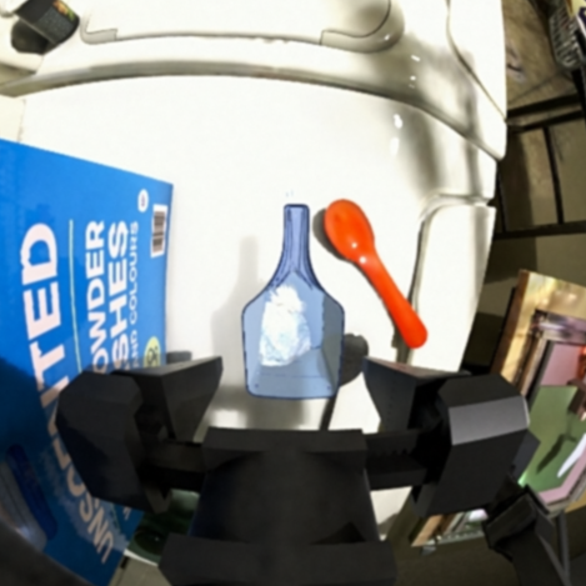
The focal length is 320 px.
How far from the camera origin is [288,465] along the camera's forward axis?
78mm

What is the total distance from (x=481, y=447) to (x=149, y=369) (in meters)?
0.14

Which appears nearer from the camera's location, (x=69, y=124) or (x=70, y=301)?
(x=70, y=301)

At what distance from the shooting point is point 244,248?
0.26 m

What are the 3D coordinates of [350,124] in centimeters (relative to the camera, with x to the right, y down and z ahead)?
(4.7, -14.0, 23.6)

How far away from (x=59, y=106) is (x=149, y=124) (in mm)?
124

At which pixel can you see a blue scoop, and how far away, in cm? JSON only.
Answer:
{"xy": [290, 361], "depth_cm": 25.3}

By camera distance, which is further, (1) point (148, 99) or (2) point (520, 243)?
(2) point (520, 243)

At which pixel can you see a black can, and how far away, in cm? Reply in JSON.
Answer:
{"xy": [55, 28], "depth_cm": 18.0}

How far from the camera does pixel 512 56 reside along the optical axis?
3.073 feet

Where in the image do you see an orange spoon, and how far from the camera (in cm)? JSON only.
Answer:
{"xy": [344, 228], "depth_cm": 25.0}

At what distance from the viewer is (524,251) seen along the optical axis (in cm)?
112.7

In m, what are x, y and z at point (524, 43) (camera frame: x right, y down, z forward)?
(1.128, -1.203, 0.911)

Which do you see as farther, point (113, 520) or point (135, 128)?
point (135, 128)

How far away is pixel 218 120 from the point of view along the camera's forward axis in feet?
0.78

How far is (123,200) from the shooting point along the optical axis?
168 mm

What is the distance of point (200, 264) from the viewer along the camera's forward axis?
10.33 inches

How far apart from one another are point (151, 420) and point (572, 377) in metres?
0.66

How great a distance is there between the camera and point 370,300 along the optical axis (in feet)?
0.88

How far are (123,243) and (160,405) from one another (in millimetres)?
106
